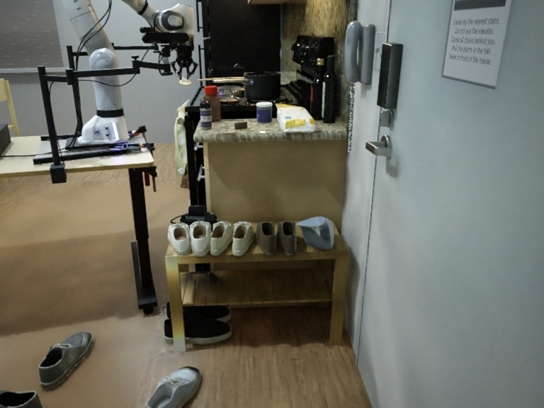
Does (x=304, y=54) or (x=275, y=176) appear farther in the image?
(x=304, y=54)

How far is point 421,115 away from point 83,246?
2240 millimetres

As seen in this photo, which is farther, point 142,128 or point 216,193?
point 142,128

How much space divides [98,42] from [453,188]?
1.569m

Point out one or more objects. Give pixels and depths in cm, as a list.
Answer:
- gray shoe (183,386): 151.2 cm
- white shoe (178,243): 161.1 cm
- wall phone handset (356,72): 150.5 cm
- bag (315,232): 164.2 cm
- grey shoe (58,359): 166.4 cm
- black shoe (194,329): 180.8 cm

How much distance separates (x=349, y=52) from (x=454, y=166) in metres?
0.718

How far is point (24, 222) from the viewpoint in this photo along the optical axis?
298.8cm

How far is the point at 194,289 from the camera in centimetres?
182.3

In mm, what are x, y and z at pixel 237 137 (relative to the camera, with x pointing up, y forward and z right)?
(263, 1721, -136)

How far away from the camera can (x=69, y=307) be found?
6.775 feet

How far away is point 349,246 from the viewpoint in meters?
1.836

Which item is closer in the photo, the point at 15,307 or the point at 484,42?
the point at 484,42

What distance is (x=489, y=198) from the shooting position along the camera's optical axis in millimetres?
792

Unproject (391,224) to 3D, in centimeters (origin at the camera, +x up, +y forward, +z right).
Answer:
(-6.1, 129.5, 34.6)

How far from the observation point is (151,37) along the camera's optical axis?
1449 millimetres

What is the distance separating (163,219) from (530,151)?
2.630 m

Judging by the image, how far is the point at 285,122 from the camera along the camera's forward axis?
1698 millimetres

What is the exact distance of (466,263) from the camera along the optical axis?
34.59 inches
